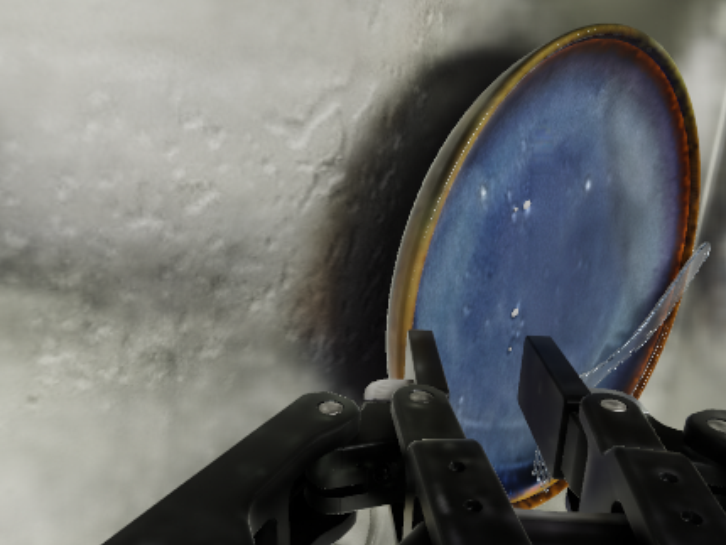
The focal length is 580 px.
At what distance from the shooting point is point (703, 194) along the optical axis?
34.8 cm

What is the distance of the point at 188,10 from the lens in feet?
0.50

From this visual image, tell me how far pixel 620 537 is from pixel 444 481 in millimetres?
28

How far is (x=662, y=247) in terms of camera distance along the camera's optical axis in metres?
0.33

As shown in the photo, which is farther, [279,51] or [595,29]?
[595,29]

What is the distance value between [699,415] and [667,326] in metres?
0.25

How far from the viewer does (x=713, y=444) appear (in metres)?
0.11

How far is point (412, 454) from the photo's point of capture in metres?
0.10

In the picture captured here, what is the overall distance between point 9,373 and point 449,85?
0.18m

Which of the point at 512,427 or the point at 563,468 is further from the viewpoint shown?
the point at 512,427

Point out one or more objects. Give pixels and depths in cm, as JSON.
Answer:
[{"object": "clear fork", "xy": [635, 341], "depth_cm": 31.3}]

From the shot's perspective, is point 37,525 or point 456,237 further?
point 456,237

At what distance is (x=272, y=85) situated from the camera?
6.87 inches

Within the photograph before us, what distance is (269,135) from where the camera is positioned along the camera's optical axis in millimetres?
178

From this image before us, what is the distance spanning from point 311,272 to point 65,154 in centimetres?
8.8

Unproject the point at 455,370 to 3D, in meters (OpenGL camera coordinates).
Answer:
(0.038, -0.041, -0.242)

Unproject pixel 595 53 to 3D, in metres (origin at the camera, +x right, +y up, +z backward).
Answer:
(0.094, 0.089, -0.237)

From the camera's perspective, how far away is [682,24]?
32.0cm
